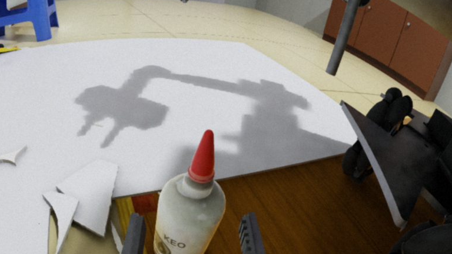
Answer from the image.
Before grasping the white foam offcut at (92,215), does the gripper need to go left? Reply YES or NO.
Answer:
YES
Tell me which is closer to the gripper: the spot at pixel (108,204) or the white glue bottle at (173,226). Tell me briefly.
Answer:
The white glue bottle at (173,226) is the nearer one.
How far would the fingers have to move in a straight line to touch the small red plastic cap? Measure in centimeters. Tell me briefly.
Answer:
My estimate: 4.3 cm.
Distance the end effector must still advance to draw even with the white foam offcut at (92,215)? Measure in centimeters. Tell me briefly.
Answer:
That'd be 7.8 cm.
